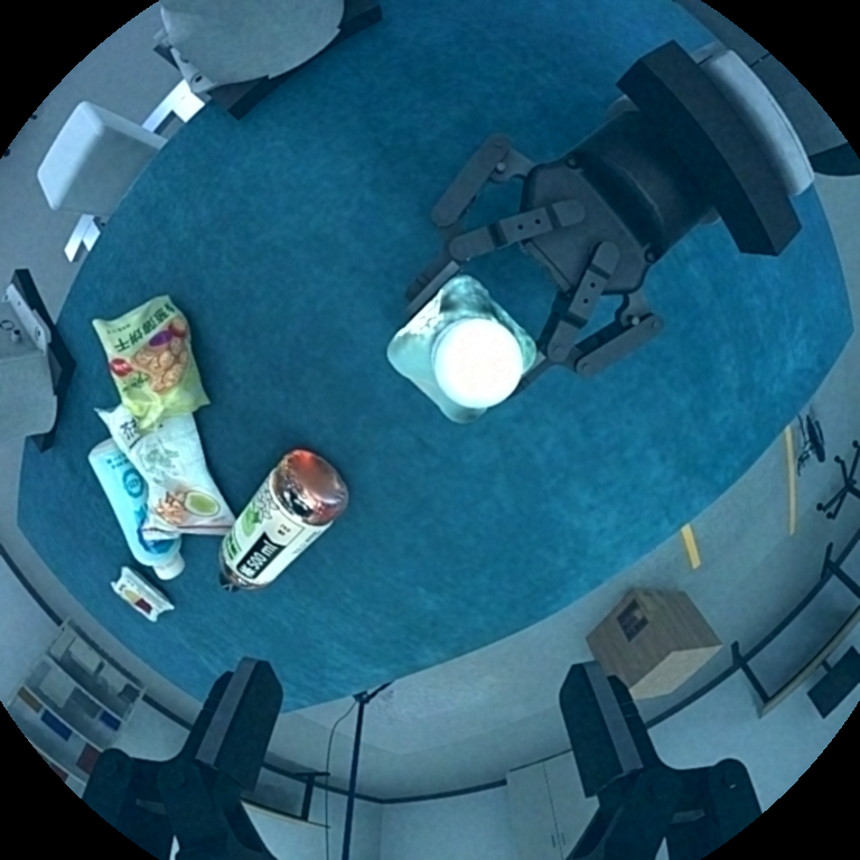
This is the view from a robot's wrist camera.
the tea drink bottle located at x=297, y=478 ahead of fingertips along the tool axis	0.171 m
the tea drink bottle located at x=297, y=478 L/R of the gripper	Left
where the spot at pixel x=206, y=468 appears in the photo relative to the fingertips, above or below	Above
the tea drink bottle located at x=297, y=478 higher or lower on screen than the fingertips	Higher
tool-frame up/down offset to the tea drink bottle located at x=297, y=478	Down by 0.016 m
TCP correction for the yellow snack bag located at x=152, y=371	Left by 0.214 m, up by 0.076 m
